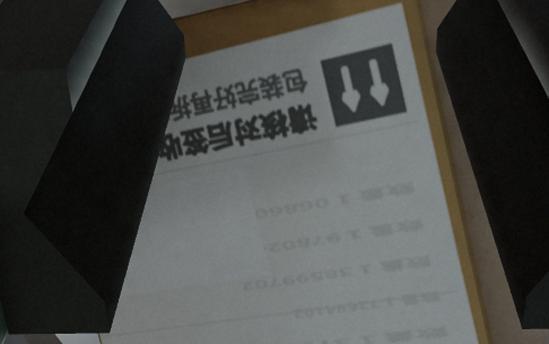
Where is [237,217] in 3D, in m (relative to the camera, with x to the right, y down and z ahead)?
(-0.007, 0.008, 0.166)

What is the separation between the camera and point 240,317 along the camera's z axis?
0.171 meters

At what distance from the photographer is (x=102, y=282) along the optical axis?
66 mm

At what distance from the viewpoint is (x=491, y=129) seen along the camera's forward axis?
0.080 meters

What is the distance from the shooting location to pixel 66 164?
6.9 cm

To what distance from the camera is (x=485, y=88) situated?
0.086 metres

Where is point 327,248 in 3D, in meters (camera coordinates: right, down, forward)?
(0.009, 0.013, 0.161)

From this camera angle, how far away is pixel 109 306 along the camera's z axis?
0.067 meters

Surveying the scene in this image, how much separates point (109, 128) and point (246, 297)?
9.5 centimetres

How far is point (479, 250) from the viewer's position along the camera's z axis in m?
0.157

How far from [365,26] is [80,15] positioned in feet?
0.300

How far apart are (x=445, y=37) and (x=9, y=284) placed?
5.8cm

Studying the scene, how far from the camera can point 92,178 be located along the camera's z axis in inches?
2.83

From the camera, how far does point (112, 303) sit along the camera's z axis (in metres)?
0.068

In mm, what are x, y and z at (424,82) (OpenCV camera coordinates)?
(25, -15, 148)
